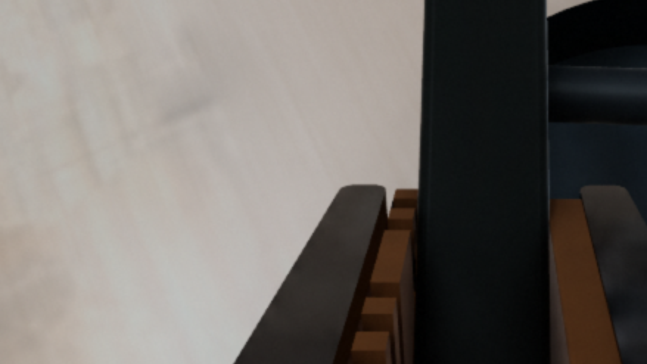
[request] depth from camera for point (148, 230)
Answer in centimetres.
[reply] About 29cm.
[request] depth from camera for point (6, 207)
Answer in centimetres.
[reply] About 31cm.
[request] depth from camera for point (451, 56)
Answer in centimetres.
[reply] About 7cm.
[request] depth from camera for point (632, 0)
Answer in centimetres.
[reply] About 25cm.
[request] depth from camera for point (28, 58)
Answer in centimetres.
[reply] About 33cm.
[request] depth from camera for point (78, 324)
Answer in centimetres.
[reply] About 29cm.
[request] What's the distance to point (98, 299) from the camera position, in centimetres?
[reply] Maybe 29cm.
